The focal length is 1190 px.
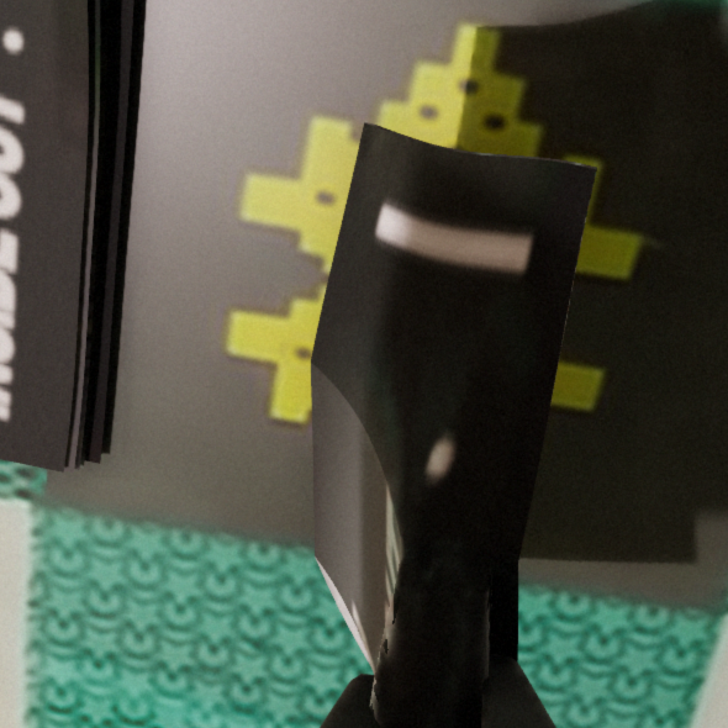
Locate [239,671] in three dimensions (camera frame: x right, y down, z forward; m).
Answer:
(-0.021, 0.053, 0.210)

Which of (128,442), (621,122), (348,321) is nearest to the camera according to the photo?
(348,321)

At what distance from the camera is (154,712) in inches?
8.50

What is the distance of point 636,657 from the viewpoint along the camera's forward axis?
201mm

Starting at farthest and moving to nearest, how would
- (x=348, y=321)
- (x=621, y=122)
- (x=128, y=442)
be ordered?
(x=128, y=442), (x=621, y=122), (x=348, y=321)

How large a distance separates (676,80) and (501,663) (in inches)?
3.39

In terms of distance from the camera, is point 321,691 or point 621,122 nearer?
point 621,122

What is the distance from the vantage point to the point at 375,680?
4.08 inches

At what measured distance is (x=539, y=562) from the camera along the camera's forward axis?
19.4 cm

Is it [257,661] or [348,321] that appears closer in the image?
[348,321]

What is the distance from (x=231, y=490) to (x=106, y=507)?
2.1cm

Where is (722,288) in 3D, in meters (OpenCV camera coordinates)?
(0.051, -0.011, 0.169)

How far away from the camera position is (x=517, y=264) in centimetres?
10.8

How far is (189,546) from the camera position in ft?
0.65

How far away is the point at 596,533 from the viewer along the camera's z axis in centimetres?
19.1

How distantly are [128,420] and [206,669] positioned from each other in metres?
0.05

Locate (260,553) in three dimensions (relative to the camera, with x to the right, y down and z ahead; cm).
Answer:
(-1.7, 3.1, 19.8)

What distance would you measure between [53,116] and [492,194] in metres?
0.07

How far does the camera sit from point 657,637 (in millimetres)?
199

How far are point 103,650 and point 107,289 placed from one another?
0.07 m

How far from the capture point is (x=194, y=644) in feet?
0.68

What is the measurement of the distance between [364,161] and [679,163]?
0.181ft

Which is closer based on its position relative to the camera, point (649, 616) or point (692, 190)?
point (692, 190)
